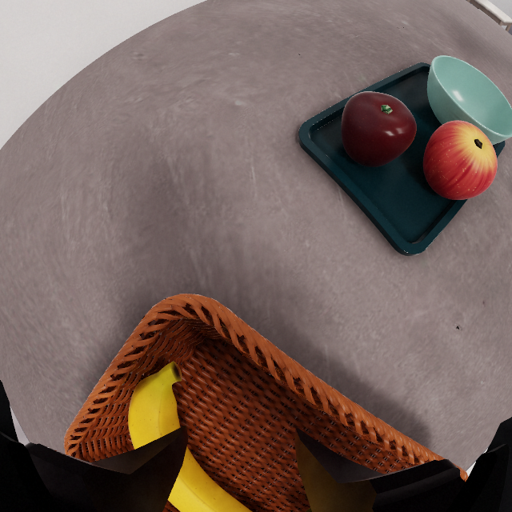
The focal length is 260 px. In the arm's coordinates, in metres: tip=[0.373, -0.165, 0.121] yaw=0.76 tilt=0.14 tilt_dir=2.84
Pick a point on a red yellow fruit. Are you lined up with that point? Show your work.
Red yellow fruit: at (454, 163)
Going straight down, the gripper lands at: (252, 397)
Gap right in the image ≈ 0.161 m
Gap up in the image ≈ 0.171 m
Image right, in the arm's axes = (cos(yaw), sin(yaw)) = (cos(0.76), sin(0.76)) = (0.725, 0.689)
Image up, in the arm's axes = (-sin(yaw), cos(yaw)) = (-0.689, 0.725)
Move = gap right × image right + gap up × image up = 0.161 × (0.725, 0.689) + 0.171 × (-0.689, 0.725) = (-0.001, 0.235) m
Goal = tip + move = (0.373, -0.165) + (-0.001, 0.235) = (0.372, 0.070) m
Length of the move = √((-0.001)² + 0.235²) = 0.235 m
Lined up (within 0.02 m)? 0.235 ≥ 0.02, so no
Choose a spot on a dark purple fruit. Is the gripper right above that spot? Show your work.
Dark purple fruit: at (388, 127)
Going straight down, the gripper lands at: (252, 397)
Gap right in the image ≈ 0.103 m
Gap up in the image ≈ 0.192 m
Image right, in the arm's axes = (cos(yaw), sin(yaw)) = (cos(0.76), sin(0.76)) = (0.725, 0.689)
Image up, in the arm's axes = (-sin(yaw), cos(yaw)) = (-0.689, 0.725)
Move = gap right × image right + gap up × image up = 0.103 × (0.725, 0.689) + 0.192 × (-0.689, 0.725) = (-0.058, 0.210) m
Goal = tip + move = (0.373, -0.165) + (-0.058, 0.210) = (0.315, 0.045) m
Length of the move = √((-0.058)² + 0.210²) = 0.218 m
Lined up (within 0.02 m)? 0.218 ≥ 0.02, so no
